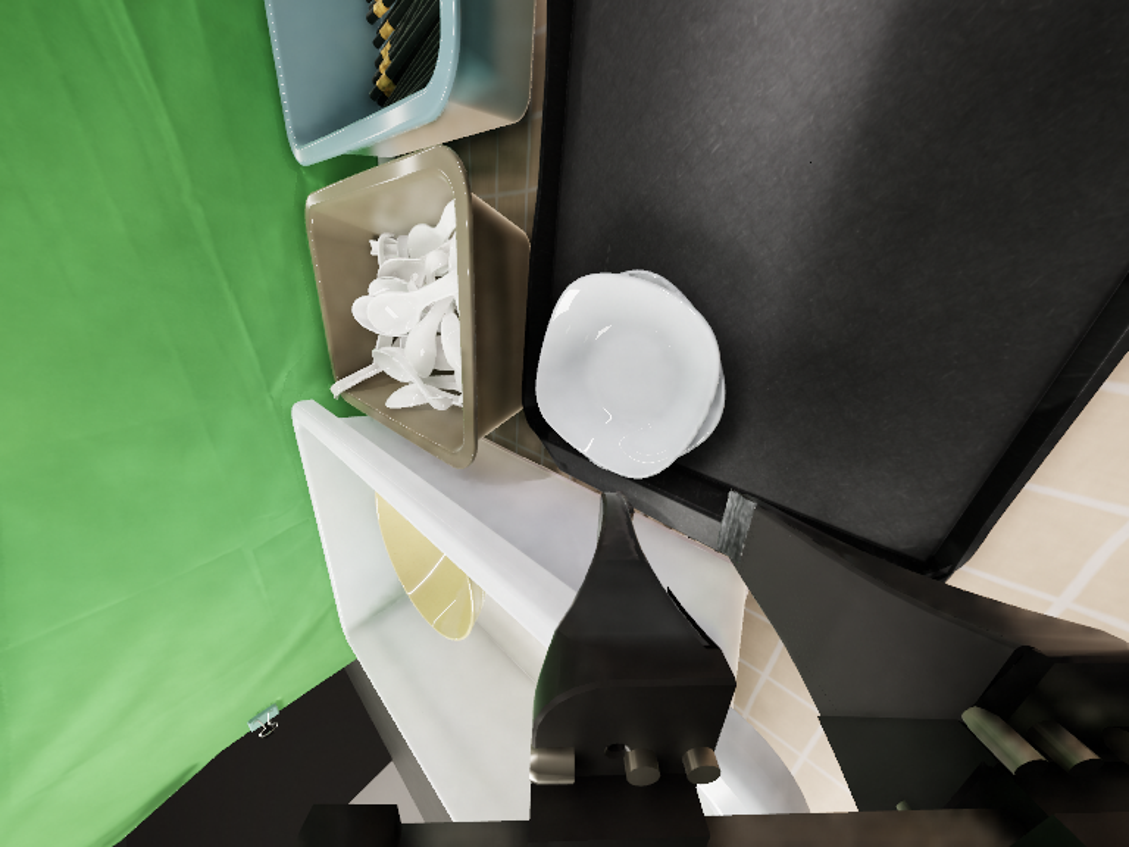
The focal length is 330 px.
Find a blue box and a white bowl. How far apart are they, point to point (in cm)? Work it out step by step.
Blue box: pixel (325, 97), depth ≈ 33.7 cm
White bowl: pixel (619, 383), depth ≈ 24.2 cm
Offset across the image ≈ 42.1 cm
Depth offset = 33.7 - 24.2 = 9.5 cm
Straight-line distance = sqrt(offset across the image^2 + depth offset^2) = sqrt(42.1^2 + 9.5^2) = 43.2 cm
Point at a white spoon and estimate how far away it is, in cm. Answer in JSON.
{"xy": [391, 366], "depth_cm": 39.8}
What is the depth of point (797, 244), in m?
0.170
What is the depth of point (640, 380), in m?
0.231
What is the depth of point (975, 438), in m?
0.147
